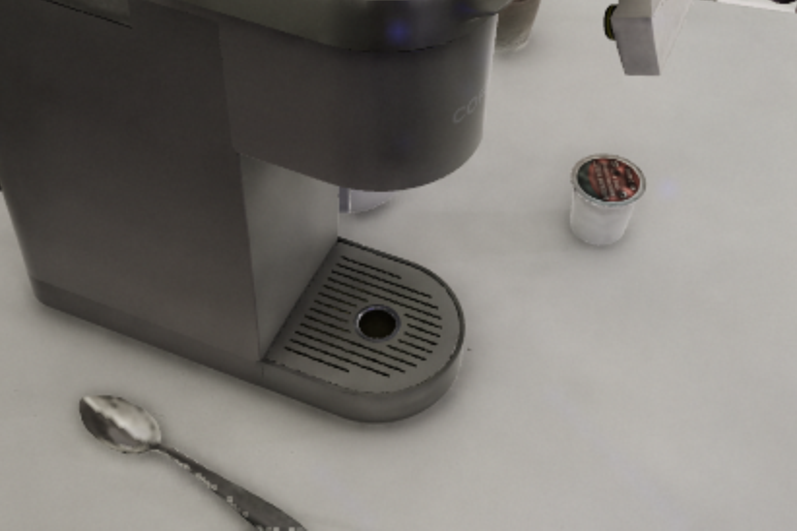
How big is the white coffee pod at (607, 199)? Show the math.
Physical span ≈ 6.1 cm
Edges: (607, 153), (607, 243)
Apparent span = 243 - 153 = 90 px
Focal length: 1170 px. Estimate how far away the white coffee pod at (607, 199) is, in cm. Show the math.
Depth = focal length × physical span / apparent span = 1170 × 6.1 / 90 = 79.3 cm
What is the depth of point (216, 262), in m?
0.624
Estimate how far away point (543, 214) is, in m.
0.811
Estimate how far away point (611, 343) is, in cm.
73.7
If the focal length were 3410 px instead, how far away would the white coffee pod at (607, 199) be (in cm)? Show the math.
Depth = focal length × physical span / apparent span = 3410 × 6.1 / 90 = 231.1 cm
